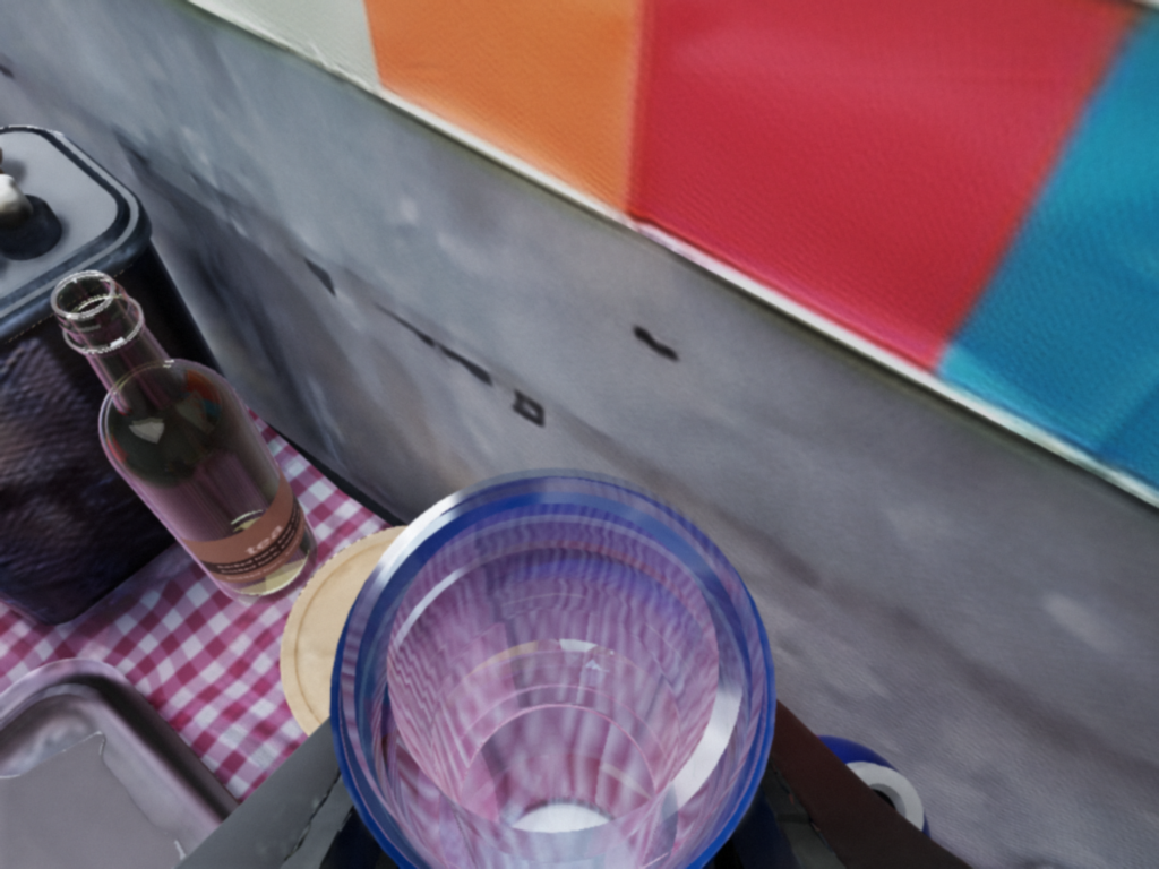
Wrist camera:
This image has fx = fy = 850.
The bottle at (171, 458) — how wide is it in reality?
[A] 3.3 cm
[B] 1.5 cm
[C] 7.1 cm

[C] 7.1 cm

